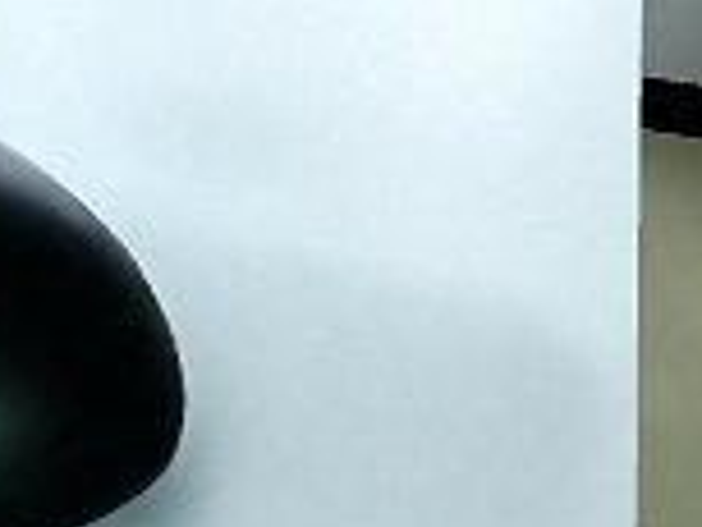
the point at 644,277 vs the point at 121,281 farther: point at 644,277
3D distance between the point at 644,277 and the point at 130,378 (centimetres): 148.5
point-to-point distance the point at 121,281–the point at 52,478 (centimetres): 3.0
